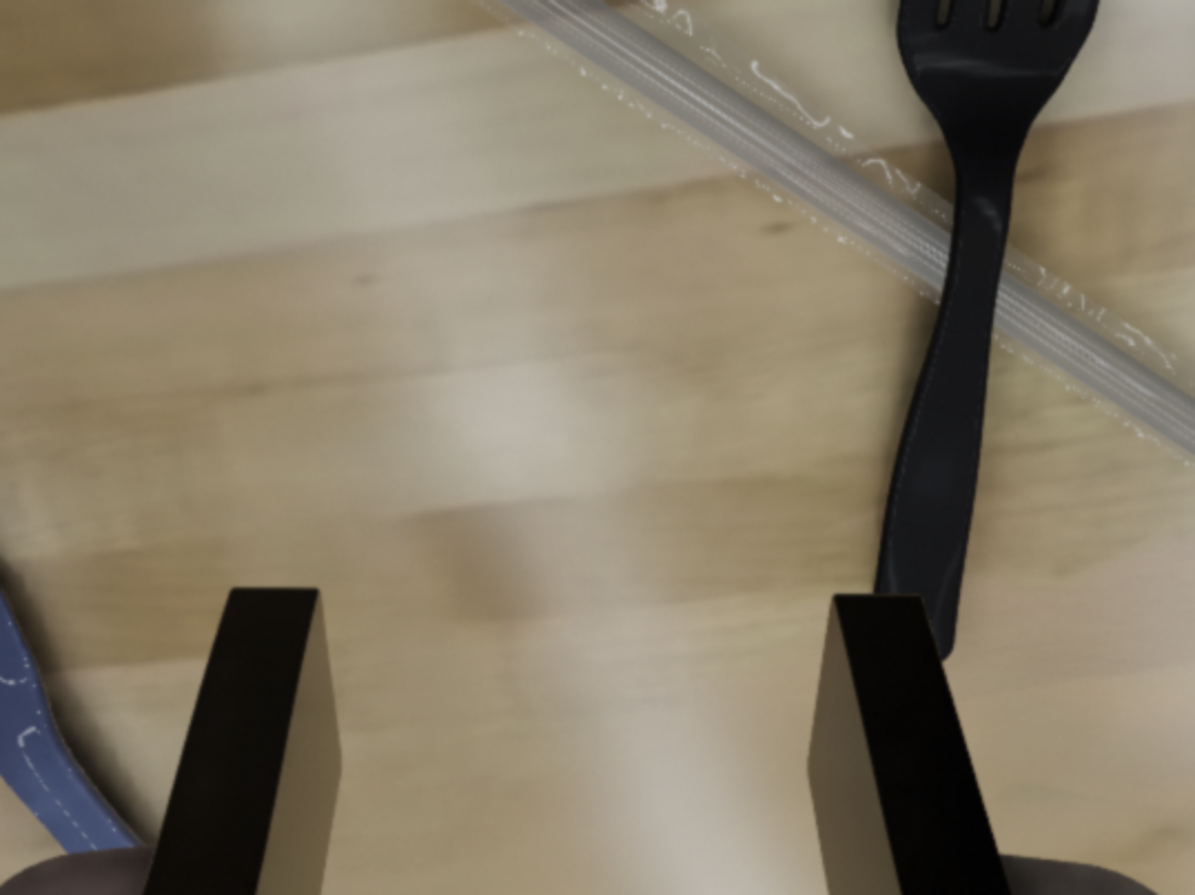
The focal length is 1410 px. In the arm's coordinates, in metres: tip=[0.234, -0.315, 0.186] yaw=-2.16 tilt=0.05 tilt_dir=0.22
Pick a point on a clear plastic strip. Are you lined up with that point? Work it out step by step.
Clear plastic strip: at (876, 198)
Where the gripper would land: (597, 192)
Gap right in the image ~ 0.040 m
Gap up in the image ~ 0.003 m
Image right, in the arm's axes = (cos(yaw), sin(yaw)) = (cos(-2.16), sin(-2.16)) = (-0.556, -0.831)
Image up, in the arm's axes = (-sin(yaw), cos(yaw)) = (0.831, -0.556)
Move = gap right * image right + gap up * image up = 0.040 * (-0.556, -0.831) + 0.003 * (0.831, -0.556) = (-0.020, -0.035) m
Target = tip + move = (0.234, -0.315) + (-0.020, -0.035) = (0.214, -0.350) m
Distance to move = sqrt((-0.020)**2 + (-0.035)**2) = 0.040 m
Lined up (within 0.02 m)? 0.040 >= 0.02, so no
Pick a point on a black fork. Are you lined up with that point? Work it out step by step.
Black fork: at (934, 450)
Where the gripper would land: (597, 192)
Gap right in the image ~ 0.056 m
Gap up in the image ~ -0.041 m
Image right, in the arm's axes = (cos(yaw), sin(yaw)) = (cos(-2.16), sin(-2.16)) = (-0.556, -0.831)
Image up, in the arm's axes = (-sin(yaw), cos(yaw)) = (0.831, -0.556)
Move = gap right * image right + gap up * image up = 0.056 * (-0.556, -0.831) + (-0.041) * (0.831, -0.556) = (-0.065, -0.024) m
Target = tip + move = (0.234, -0.315) + (-0.065, -0.024) = (0.169, -0.339) m
Distance to move = sqrt((-0.065)**2 + (-0.024)**2) = 0.069 m
Lined up (within 0.02 m)? 0.069 >= 0.02, so no
